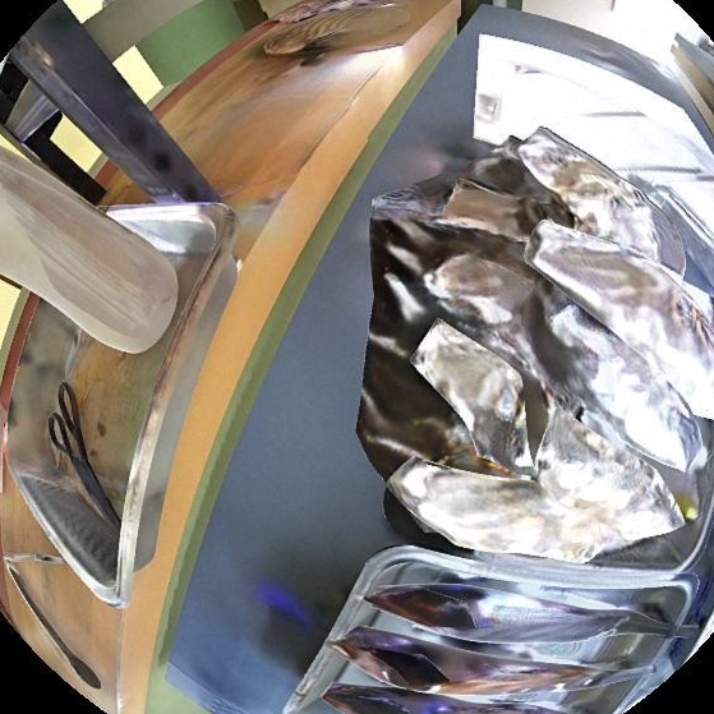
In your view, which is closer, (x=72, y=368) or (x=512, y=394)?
(x=512, y=394)

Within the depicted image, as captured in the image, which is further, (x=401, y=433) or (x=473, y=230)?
(x=473, y=230)

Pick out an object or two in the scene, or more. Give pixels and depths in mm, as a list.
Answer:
- foil wrapped food (471, 368): 196 mm
- fish (368, 652): 187 mm
- translucent whitish pouch (116, 281): 177 mm

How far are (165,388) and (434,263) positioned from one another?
0.199m

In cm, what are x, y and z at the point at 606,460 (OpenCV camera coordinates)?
(17.0, 7.5, 16.1)

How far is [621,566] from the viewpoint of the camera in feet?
0.541

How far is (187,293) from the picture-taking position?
24.1 cm

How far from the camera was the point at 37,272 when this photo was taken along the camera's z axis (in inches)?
4.92

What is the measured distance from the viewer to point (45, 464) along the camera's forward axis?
23.0cm

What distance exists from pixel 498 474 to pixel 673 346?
6.36 inches

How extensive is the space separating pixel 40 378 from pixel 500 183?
1.804ft

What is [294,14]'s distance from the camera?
0.413 m

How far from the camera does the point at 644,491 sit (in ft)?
0.514

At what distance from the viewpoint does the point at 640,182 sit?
27.4 centimetres

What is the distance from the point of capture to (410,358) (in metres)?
0.216

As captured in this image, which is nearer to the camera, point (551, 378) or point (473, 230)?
point (551, 378)

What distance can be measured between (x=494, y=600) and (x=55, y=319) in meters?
0.537

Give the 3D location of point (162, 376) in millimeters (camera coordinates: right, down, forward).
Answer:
(-116, 13, 164)
